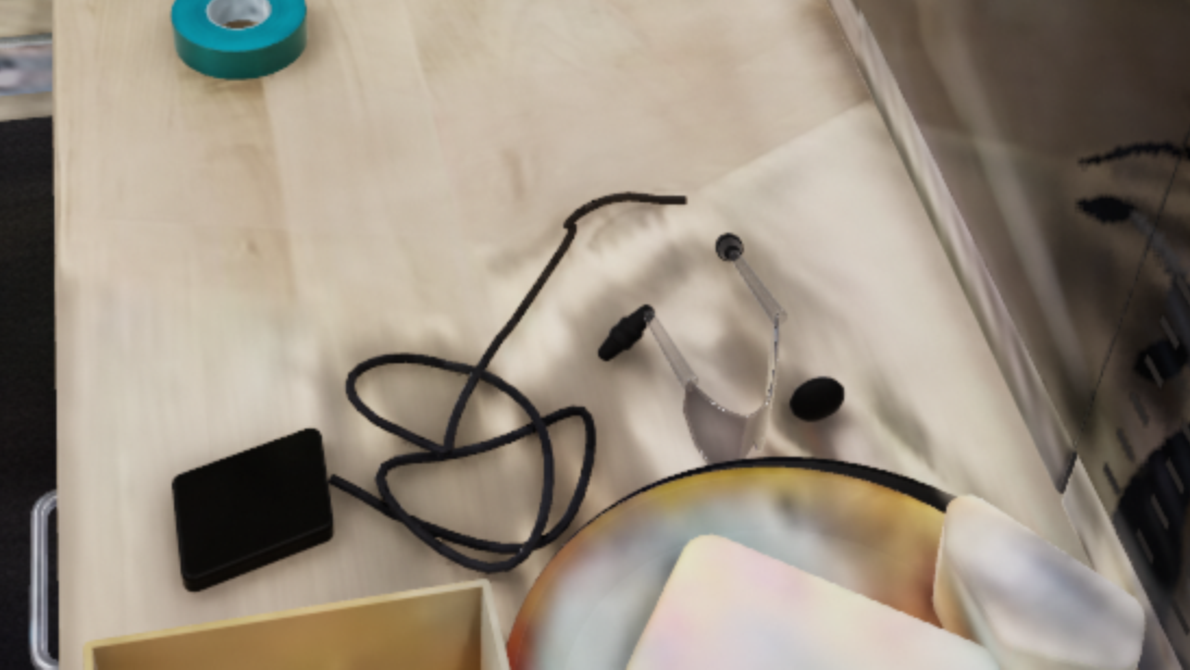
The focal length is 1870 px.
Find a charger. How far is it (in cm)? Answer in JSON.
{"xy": [257, 510], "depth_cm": 77.4}
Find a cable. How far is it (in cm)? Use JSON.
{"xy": [362, 494], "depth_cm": 78.7}
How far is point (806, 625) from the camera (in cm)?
70.1
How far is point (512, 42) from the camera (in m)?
1.027
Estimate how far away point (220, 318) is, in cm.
86.8
